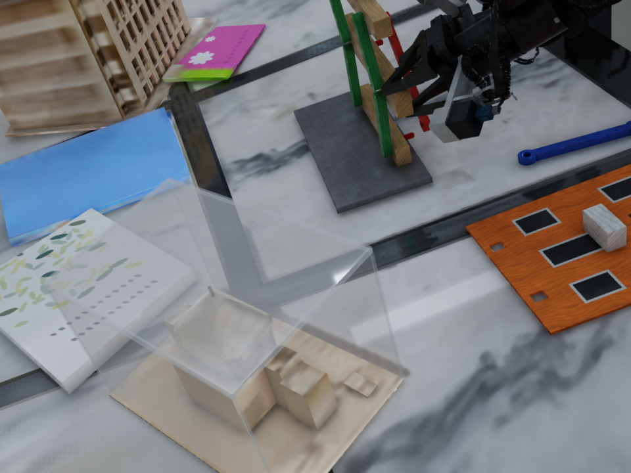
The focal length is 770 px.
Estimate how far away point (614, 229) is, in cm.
80.2
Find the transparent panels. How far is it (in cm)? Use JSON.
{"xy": [208, 309], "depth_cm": 67.5}
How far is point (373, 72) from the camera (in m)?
0.933
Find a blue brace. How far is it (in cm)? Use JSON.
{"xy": [618, 131], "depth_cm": 95.1}
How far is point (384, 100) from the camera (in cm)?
95.1
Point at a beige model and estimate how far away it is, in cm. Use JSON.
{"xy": [198, 456], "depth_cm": 78.3}
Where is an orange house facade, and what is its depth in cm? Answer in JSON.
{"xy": [597, 246], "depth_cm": 82.9}
